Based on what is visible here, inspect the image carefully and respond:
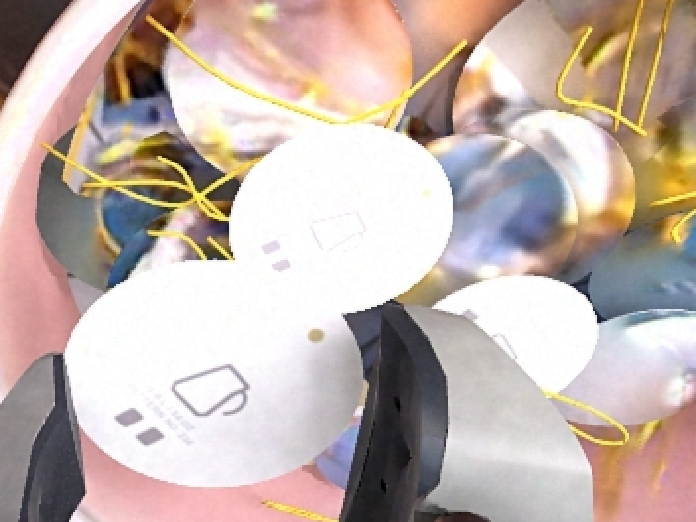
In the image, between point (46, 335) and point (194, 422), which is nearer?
point (194, 422)

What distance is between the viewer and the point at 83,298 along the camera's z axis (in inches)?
7.86

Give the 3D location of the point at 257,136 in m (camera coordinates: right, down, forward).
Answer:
(-0.022, -0.028, 0.170)

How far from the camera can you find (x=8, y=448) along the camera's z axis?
0.095 m

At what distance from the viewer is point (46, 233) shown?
0.179m

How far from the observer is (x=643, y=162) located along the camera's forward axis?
195 millimetres

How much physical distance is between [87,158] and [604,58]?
4.59 inches

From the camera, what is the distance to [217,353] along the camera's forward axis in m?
0.120

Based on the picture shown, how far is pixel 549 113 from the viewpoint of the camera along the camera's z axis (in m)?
0.180

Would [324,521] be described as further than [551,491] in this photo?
Yes

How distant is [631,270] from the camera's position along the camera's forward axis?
0.699 feet

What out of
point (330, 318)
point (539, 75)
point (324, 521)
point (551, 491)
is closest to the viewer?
point (551, 491)

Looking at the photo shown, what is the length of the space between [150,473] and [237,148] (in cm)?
7.8

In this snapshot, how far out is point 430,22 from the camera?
0.168 metres

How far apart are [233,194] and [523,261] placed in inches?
2.95

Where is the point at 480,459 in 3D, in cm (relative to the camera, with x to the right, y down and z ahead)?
(1.4, 2.2, 8.4)

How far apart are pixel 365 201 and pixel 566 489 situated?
0.099 metres

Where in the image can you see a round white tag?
[182,349]
